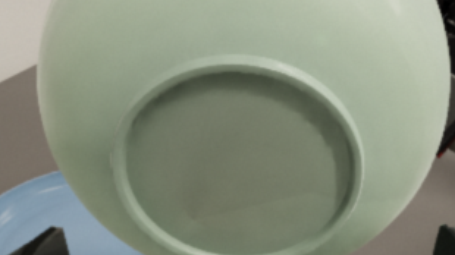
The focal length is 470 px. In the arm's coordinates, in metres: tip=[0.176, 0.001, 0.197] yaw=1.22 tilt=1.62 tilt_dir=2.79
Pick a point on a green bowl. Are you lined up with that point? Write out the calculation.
Green bowl: pixel (261, 75)
Spot straight below the gripper: below the picture
Error right in the picture: about 0.001 m
Error up in the picture: about 0.022 m
Picture right, in the arm's axes = (cos(yaw), sin(yaw)) = (cos(1.22), sin(1.22)) = (0.344, 0.939)
Picture up, in the arm's axes = (-sin(yaw), cos(yaw)) = (-0.939, 0.344)
Move = error right * picture right + error up * picture up = 0.001 * (0.344, 0.939) + 0.022 * (-0.939, 0.344) = (-0.020, 0.009) m
Goal = tip + move = (0.176, 0.001) + (-0.020, 0.009) = (0.156, 0.010) m
Distance to move = sqrt((-0.020)^2 + 0.009^2) = 0.022 m
Lined up (within 0.02 m)? 0.022 >= 0.02, so no
